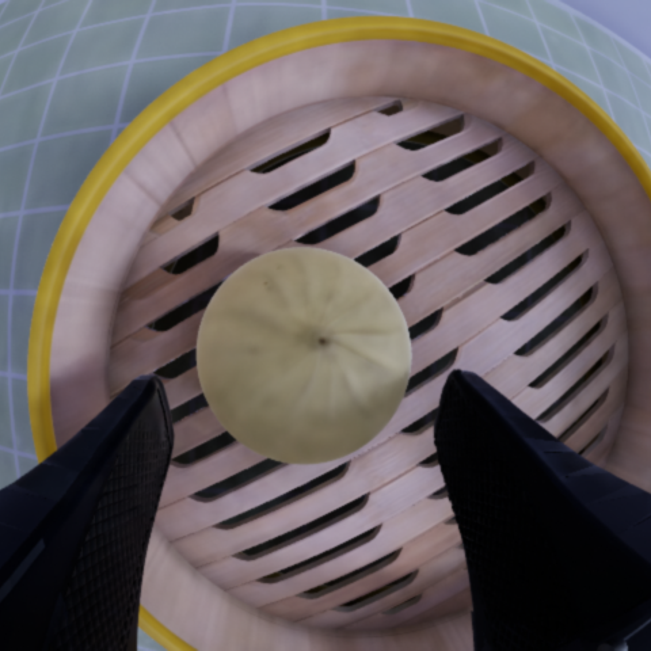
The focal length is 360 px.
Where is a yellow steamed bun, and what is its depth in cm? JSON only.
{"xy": [318, 392], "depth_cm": 7.0}
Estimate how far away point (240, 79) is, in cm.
7.9
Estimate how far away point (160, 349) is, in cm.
10.9
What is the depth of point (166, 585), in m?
0.091
